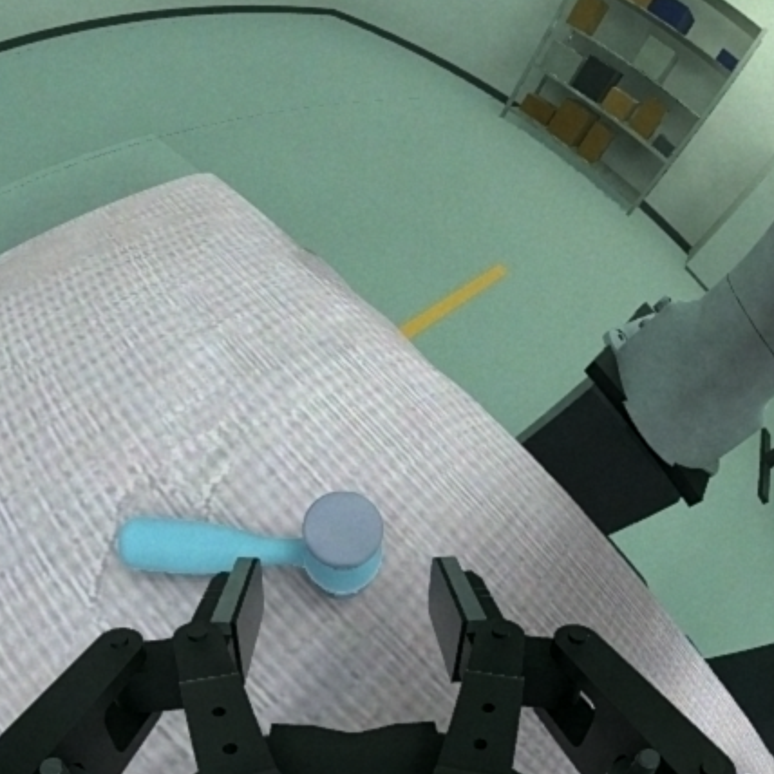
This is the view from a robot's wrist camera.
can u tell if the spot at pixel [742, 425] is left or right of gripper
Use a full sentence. The spot at pixel [742, 425] is positioned to the gripper's right.
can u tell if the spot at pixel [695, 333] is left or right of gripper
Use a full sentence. The spot at pixel [695, 333] is positioned to the gripper's right.
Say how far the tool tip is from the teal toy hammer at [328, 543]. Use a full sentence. Measured at the fingertips, my distance to the teal toy hammer at [328, 543] is 1.2in.
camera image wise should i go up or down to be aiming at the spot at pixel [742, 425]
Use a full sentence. From the wrist cam's viewpoint, getting the tool on the spot at pixel [742, 425] means going up.
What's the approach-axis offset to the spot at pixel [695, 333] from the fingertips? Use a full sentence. Looking down the gripper's axis, the fingertips are behind the spot at pixel [695, 333] by 7.0in.
